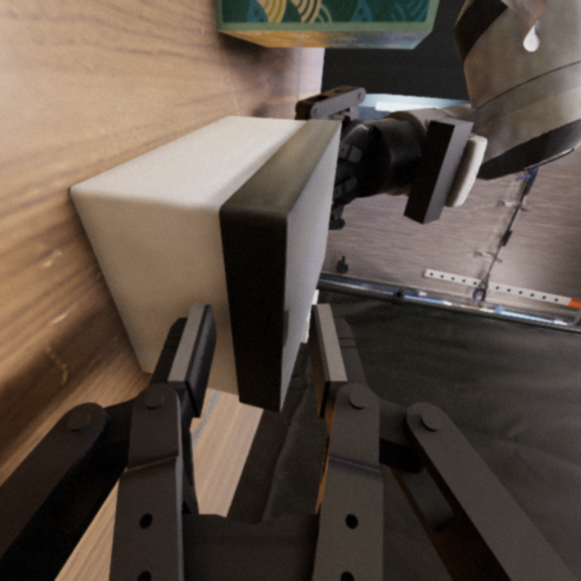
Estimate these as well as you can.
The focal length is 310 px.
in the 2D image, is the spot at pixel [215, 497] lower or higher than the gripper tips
lower

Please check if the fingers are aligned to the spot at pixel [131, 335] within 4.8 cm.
no

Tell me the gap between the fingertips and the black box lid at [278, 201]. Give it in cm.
5.0 cm

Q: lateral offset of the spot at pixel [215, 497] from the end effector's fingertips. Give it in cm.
left 6.8 cm

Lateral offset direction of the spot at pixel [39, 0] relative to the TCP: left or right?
left

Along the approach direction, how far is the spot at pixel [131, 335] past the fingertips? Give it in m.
0.023 m

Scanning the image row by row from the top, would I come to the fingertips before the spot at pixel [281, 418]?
yes

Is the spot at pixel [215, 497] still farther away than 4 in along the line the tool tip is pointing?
no

